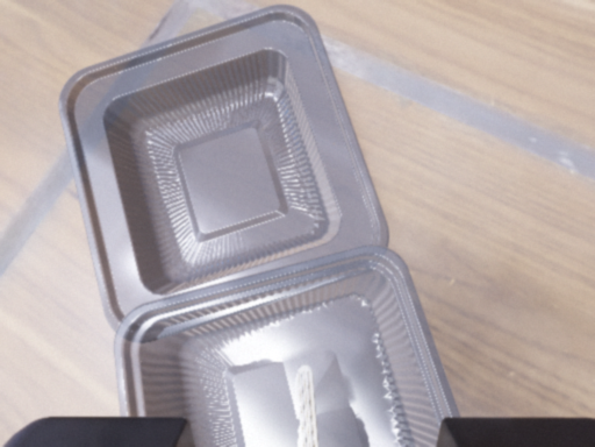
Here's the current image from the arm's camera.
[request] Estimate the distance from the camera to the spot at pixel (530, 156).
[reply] Approximately 8.8 inches.
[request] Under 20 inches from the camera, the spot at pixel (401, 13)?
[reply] yes
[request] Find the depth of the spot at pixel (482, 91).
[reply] Maybe 9.3 inches.
